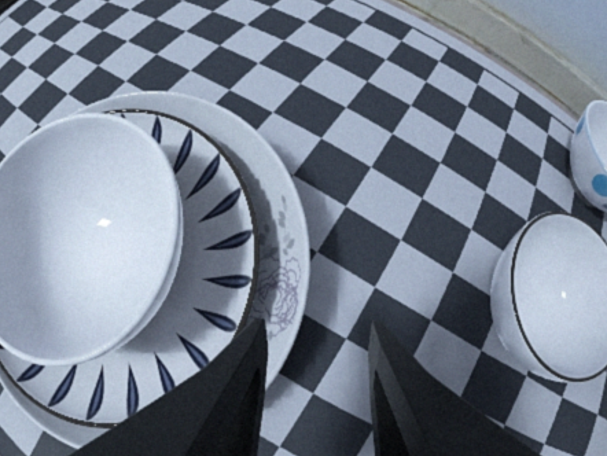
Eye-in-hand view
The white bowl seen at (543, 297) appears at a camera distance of 0.231 m.
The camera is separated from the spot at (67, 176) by 0.175 m.
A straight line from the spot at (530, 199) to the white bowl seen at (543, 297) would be 0.089 m long.
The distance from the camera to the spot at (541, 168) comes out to 0.288 m.
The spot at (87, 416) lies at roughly 0.146 m from the camera.
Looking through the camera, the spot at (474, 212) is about 0.262 m away.
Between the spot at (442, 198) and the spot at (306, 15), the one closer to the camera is the spot at (442, 198).
